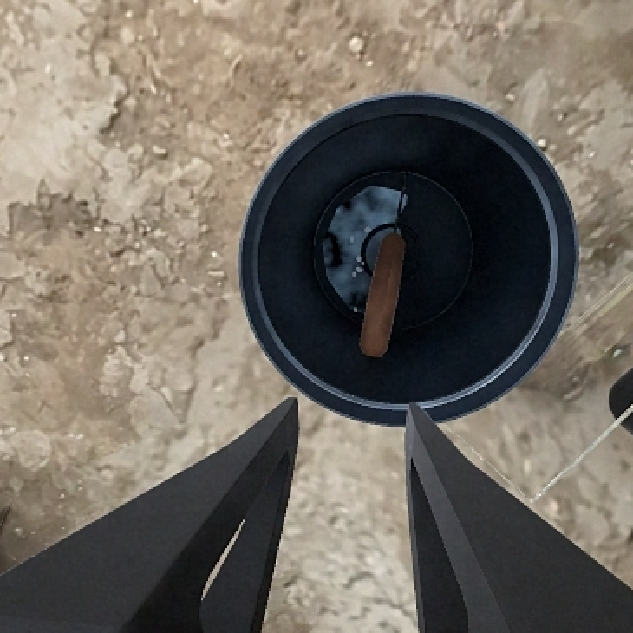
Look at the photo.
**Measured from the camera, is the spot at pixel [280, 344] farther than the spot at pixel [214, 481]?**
Yes.

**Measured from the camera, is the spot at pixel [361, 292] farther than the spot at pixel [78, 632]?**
Yes.

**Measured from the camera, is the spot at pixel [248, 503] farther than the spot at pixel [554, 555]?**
Yes.

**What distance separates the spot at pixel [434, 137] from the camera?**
Approx. 17.8 cm.

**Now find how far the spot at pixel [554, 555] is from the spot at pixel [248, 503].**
Approx. 5.0 cm.

